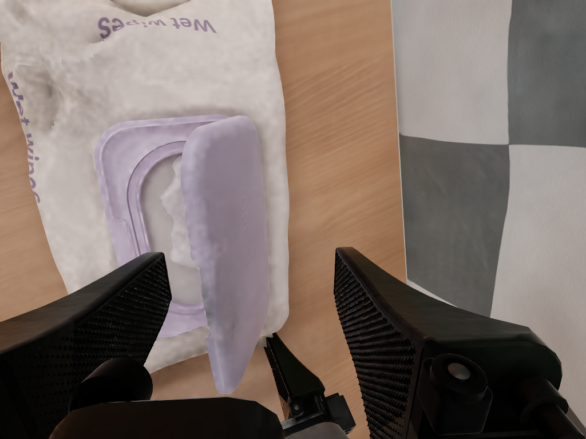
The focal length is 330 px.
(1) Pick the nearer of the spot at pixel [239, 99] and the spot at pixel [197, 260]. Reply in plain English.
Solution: It's the spot at pixel [197, 260].
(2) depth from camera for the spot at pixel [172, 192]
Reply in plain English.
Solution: It's about 0.150m away.
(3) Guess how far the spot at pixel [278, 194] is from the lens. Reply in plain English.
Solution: 0.176m.
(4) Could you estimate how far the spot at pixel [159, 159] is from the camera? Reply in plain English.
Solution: 0.141m, roughly.
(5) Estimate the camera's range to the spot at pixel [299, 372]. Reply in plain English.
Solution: I'd estimate 0.215m.
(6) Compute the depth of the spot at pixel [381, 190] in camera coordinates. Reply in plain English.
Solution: Around 0.290m.
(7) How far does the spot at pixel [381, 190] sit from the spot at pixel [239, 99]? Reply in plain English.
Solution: Straight line: 0.174m.
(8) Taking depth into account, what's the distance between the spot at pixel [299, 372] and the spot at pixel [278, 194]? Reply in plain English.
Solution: About 0.120m apart.
